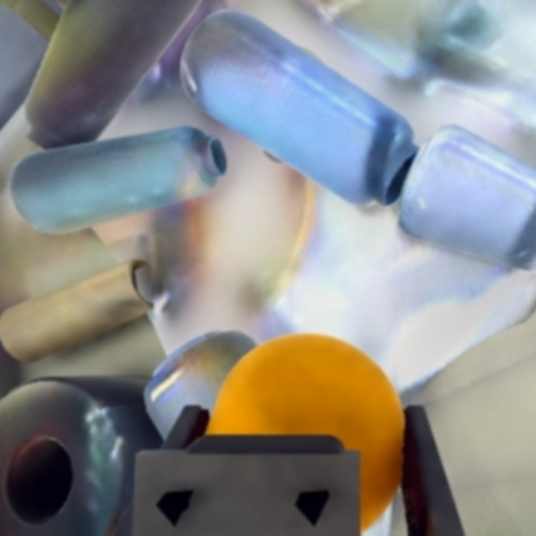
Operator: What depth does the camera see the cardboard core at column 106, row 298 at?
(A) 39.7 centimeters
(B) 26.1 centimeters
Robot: B
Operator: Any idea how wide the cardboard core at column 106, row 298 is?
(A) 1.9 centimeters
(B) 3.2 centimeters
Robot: B
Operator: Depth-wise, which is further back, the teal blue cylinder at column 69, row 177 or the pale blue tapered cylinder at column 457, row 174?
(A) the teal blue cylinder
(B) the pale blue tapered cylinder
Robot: A
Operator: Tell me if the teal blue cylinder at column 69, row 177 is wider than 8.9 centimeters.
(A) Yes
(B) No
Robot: B
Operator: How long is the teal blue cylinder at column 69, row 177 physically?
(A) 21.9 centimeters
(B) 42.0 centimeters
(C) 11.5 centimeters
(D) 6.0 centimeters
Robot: C
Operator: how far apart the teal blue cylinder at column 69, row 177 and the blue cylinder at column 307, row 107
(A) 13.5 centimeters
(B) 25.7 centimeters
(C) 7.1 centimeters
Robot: A
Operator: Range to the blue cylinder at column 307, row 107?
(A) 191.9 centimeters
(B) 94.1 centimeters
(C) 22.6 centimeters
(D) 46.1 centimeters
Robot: C
